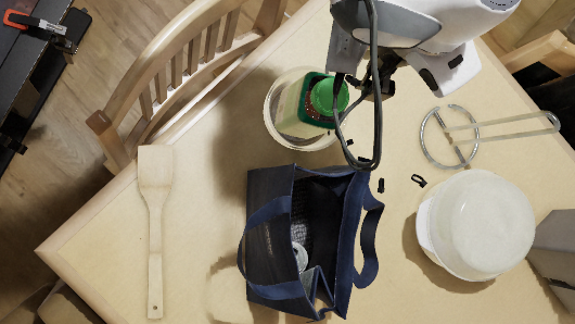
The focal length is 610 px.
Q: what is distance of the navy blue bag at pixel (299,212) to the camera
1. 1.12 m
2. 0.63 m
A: 1. 1.12 m
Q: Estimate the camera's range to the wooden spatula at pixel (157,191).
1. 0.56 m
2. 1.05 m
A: 2. 1.05 m
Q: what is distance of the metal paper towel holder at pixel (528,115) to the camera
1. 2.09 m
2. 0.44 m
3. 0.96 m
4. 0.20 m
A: 3. 0.96 m
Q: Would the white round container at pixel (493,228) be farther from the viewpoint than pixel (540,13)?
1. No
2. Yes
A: 1. No
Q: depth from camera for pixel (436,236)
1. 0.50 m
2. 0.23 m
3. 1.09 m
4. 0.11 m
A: 3. 1.09 m
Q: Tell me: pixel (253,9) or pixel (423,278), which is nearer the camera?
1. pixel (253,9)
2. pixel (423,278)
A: 2. pixel (423,278)
